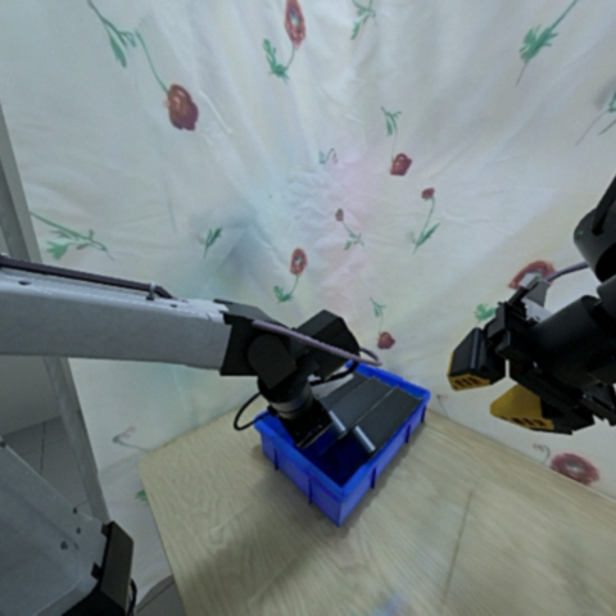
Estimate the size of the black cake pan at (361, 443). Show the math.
Actual span: about 21.8 cm
Edges: (340, 464), (410, 393)
Apparent span = sqrt((410 - 340)^2 + (464 - 393)^2) = 100 px
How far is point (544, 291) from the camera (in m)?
0.266
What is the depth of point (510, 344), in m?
0.205
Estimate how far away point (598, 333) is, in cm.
17.4
